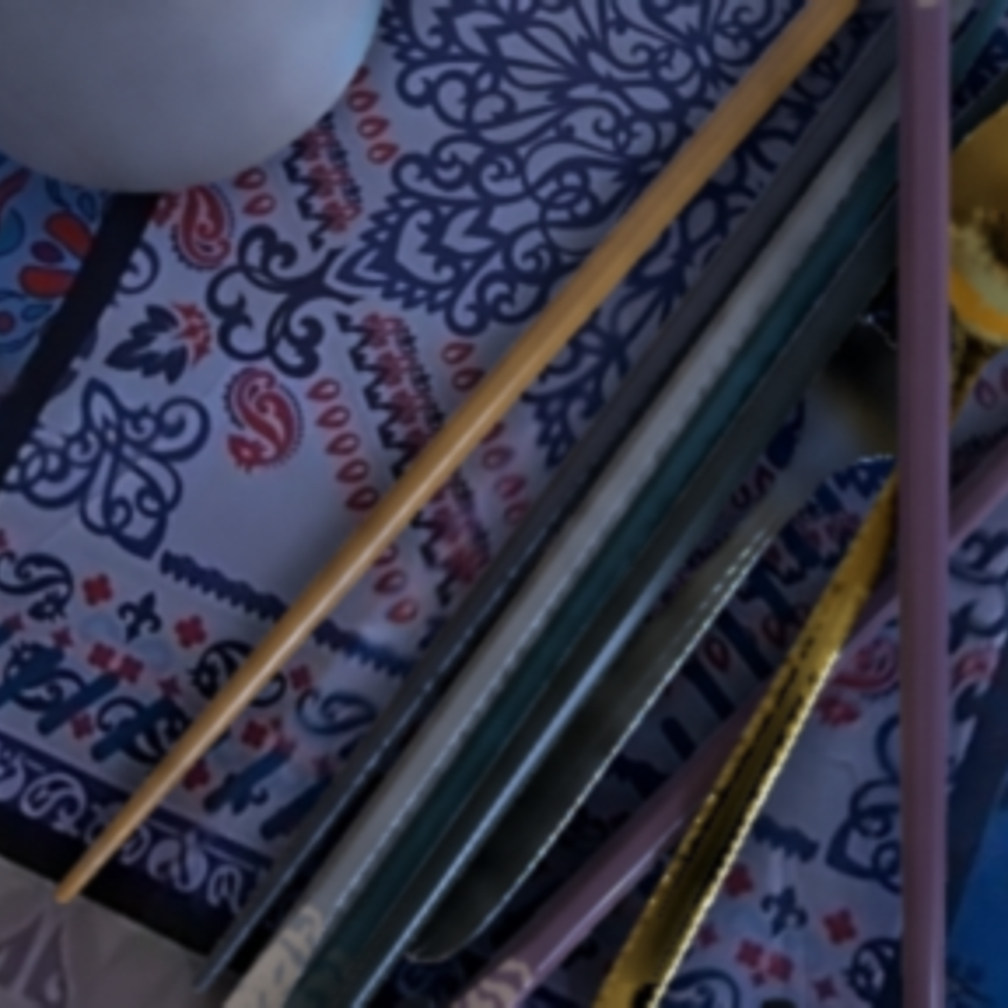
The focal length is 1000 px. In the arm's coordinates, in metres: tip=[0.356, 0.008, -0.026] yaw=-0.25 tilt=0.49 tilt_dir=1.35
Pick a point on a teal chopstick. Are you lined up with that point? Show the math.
Teal chopstick: pixel (558, 645)
Going straight down, the gripper lands at: (613, 918)
Offset right in the picture ≈ -0.009 m
Offset up in the picture ≈ 0.043 m
Picture right, in the arm's axes = (cos(yaw), sin(yaw)) = (cos(-0.25), sin(-0.25)) = (0.969, -0.247)
Picture up, in the arm's axes = (-sin(yaw), cos(yaw)) = (0.247, 0.969)
Move = offset right × picture right + offset up × picture up = -0.009 × (0.969, -0.247) + 0.043 × (0.247, 0.969) = (0.002, 0.044) m
New position = tip + move = (0.356, 0.008) + (0.002, 0.044) = (0.358, 0.052) m
Distance to move = √(0.002² + 0.044²) = 0.044 m
Lined up (within 0.02 m)? 0.044 ≥ 0.02, so no
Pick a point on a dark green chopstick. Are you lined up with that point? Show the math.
Dark green chopstick: pixel (862, 281)
Going straight down, the gripper lands at: (613, 918)
Offset right in the picture ≈ 0.041 m
Offset up in the picture ≈ 0.104 m
Picture right, in the arm's axes = (cos(yaw), sin(yaw)) = (cos(-0.25), sin(-0.25)) = (0.969, -0.247)
Picture up, in the arm's axes = (-sin(yaw), cos(yaw)) = (0.247, 0.969)
Move = offset right × picture right + offset up × picture up = 0.041 × (0.969, -0.247) + 0.104 × (0.247, 0.969) = (0.065, 0.091) m
New position = tip + move = (0.356, 0.008) + (0.065, 0.091) = (0.421, 0.099) m
Distance to move = √(0.065² + 0.091²) = 0.112 m
Lined up (within 0.02 m)? 0.112 ≥ 0.02, so no
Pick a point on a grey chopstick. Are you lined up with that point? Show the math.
Grey chopstick: pixel (656, 376)
Going straight down, the gripper lands at: (613, 918)
Offset right in the picture ≈ 0.006 m
Offset up in the picture ≈ 0.089 m
Picture right, in the arm's axes = (cos(yaw), sin(yaw)) = (cos(-0.25), sin(-0.25)) = (0.969, -0.247)
Picture up, in the arm's axes = (-sin(yaw), cos(yaw)) = (0.247, 0.969)
Move = offset right × picture right + offset up × picture up = 0.006 × (0.969, -0.247) + 0.089 × (0.247, 0.969) = (0.028, 0.085) m
New position = tip + move = (0.356, 0.008) + (0.028, 0.085) = (0.384, 0.093) m
Distance to move = √(0.028² + 0.085²) = 0.089 m
Lined up (within 0.02 m)? 0.089 ≥ 0.02, so no
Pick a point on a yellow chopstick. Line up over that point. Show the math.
Yellow chopstick: pixel (607, 253)
Going straight down, the gripper lands at: (613, 918)
Offset right in the picture ≈ -0.003 m
Offset up in the picture ≈ 0.112 m
Picture right, in the arm's axes = (cos(yaw), sin(yaw)) = (cos(-0.25), sin(-0.25)) = (0.969, -0.247)
Picture up, in the arm's axes = (-sin(yaw), cos(yaw)) = (0.247, 0.969)
Move = offset right × picture right + offset up × picture up = -0.003 × (0.969, -0.247) + 0.112 × (0.247, 0.969) = (0.025, 0.109) m
New position = tip + move = (0.356, 0.008) + (0.025, 0.109) = (0.381, 0.117) m
Distance to move = √(0.025² + 0.109²) = 0.112 m
Already lined up (within 0.02 m)? 0.112 ≥ 0.02, so no
